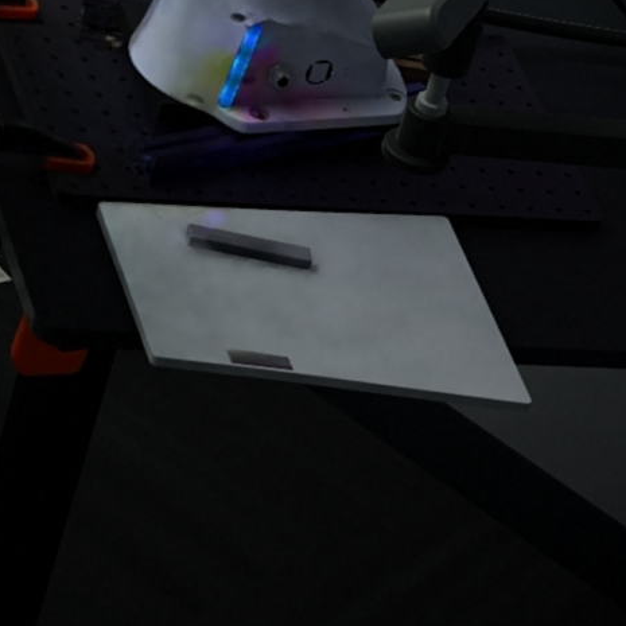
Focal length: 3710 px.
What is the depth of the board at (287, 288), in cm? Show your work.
Actual size ≈ 29.3 cm
Edge pixels: (115, 267), (492, 315)
Size in pixels = √((492 − 115)² + (315 − 267)²) = 380 px
Distance = focal length × actual size ÷ size in pixels = 3710 × 29.3 ÷ 380 = 286.1 cm
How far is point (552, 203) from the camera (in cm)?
297.3
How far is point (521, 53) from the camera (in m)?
3.19
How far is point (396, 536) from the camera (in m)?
4.01
